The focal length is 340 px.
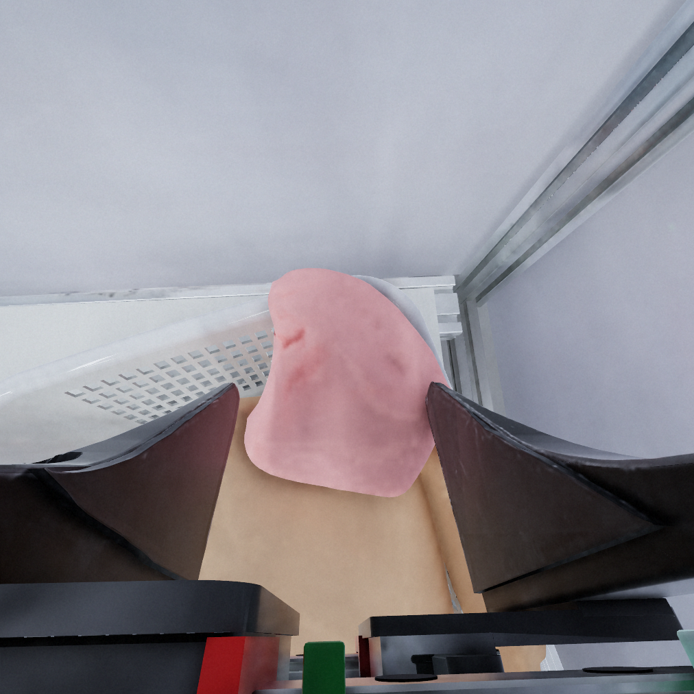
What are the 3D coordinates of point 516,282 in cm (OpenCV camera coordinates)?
(15.9, -6.0, 32.1)

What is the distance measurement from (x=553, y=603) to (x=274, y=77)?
0.705ft

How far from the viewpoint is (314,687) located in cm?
2.4

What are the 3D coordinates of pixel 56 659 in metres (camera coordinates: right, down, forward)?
(-0.020, 0.022, 0.024)

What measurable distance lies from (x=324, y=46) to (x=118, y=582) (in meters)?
0.191

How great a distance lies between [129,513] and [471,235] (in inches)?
12.39

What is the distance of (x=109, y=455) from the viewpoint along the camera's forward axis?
0.072m

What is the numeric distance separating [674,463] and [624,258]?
0.691 feet

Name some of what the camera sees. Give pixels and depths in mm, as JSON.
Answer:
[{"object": "white laundry basket", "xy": [29, 406], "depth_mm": 199}]

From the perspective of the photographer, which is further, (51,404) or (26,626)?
(51,404)

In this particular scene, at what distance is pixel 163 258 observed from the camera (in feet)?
1.032

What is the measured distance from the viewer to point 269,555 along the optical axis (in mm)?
182

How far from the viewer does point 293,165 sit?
0.701 ft

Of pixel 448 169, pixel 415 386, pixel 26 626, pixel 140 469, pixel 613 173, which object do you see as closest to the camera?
pixel 26 626

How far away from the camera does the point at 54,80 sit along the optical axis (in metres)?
0.155

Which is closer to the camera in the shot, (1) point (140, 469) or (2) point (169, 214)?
(1) point (140, 469)

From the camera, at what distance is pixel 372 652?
7.7 centimetres

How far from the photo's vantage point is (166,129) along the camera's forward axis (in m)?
0.183
